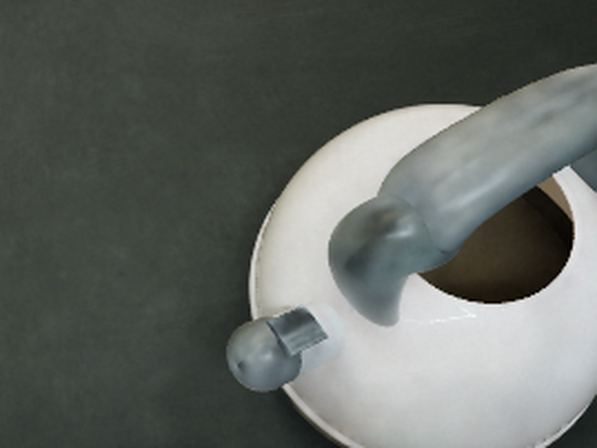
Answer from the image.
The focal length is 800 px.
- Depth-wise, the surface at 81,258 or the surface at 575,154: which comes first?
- the surface at 575,154
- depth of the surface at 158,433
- Close to 10.4 inches.
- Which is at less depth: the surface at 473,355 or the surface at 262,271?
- The surface at 473,355 is the nearer one.
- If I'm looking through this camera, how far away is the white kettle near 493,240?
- The camera is 12.2 inches from the white kettle near 493,240.
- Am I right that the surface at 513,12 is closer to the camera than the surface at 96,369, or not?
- No.
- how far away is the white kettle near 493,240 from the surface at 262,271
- Roughly 3.8 inches.
